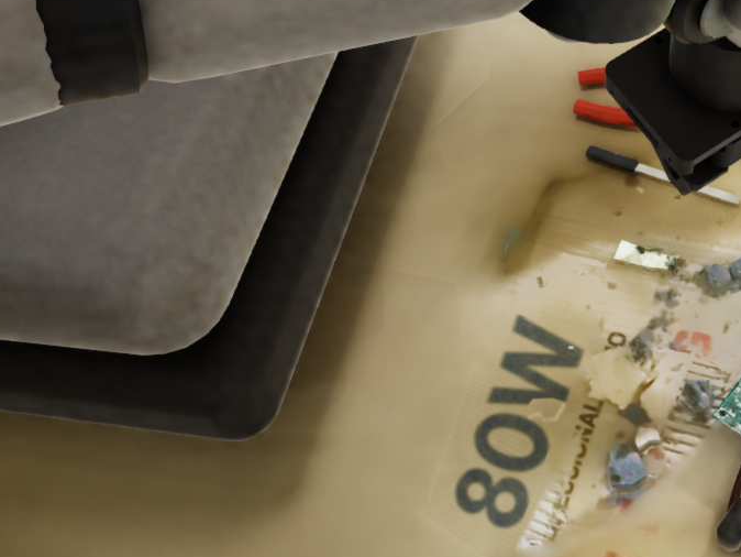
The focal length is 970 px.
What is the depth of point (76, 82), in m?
0.24
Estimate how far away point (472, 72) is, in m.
0.75
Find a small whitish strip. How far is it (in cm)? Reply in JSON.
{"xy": [653, 258], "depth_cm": 61.7}
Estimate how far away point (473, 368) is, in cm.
59.3
